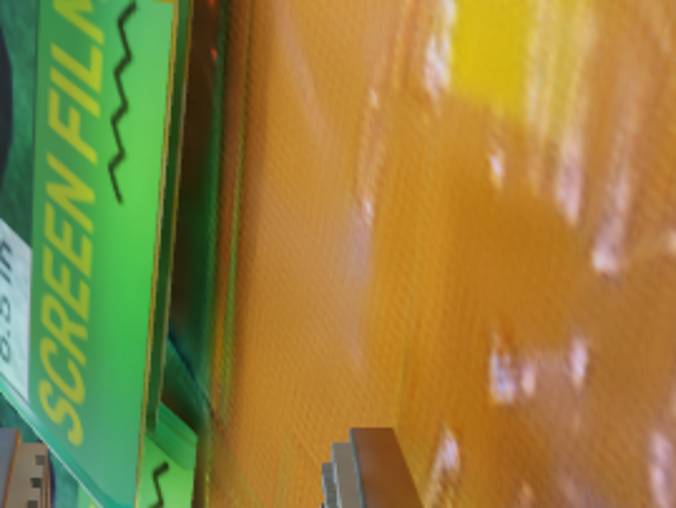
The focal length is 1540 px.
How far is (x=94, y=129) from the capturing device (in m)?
0.216

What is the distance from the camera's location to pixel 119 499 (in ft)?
0.786

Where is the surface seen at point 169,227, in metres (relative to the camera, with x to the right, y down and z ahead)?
(-0.026, -0.004, 0.232)

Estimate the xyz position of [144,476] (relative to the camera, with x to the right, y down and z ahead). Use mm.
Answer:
(-34, 39, 267)

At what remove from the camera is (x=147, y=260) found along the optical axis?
0.711 feet

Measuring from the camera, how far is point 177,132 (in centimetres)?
22.4

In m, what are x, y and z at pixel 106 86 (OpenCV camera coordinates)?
(-0.032, -0.023, 0.210)

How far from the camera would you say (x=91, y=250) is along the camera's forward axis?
0.738 feet

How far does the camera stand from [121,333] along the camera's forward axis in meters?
0.224

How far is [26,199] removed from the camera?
0.783 feet

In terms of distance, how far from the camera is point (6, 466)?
153 mm

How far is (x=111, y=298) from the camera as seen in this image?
8.79 inches
